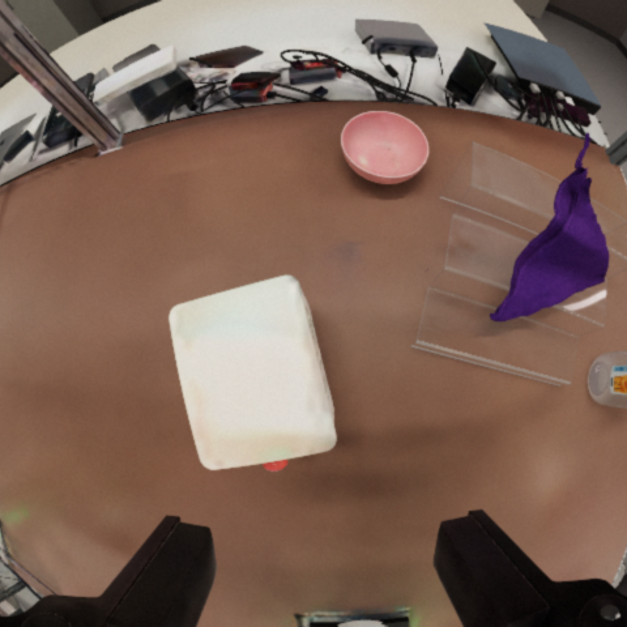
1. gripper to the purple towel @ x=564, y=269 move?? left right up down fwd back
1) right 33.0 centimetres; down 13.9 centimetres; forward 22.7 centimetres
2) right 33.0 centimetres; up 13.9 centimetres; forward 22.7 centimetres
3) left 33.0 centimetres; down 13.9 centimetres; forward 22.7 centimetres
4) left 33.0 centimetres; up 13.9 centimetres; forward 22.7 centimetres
2
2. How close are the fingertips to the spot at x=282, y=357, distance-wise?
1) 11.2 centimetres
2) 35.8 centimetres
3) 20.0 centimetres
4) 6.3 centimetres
3
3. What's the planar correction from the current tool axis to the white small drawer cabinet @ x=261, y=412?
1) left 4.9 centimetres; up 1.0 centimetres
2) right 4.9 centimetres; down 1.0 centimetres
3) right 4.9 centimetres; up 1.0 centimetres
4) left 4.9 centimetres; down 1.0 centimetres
4
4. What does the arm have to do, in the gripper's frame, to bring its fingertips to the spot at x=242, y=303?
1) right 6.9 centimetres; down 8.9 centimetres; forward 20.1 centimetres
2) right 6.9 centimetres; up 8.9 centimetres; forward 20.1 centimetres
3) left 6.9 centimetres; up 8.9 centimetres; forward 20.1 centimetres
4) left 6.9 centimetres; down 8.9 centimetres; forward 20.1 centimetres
3
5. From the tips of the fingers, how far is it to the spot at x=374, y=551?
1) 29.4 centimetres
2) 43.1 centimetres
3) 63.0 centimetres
2
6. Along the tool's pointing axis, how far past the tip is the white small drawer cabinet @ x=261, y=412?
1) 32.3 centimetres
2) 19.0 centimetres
2
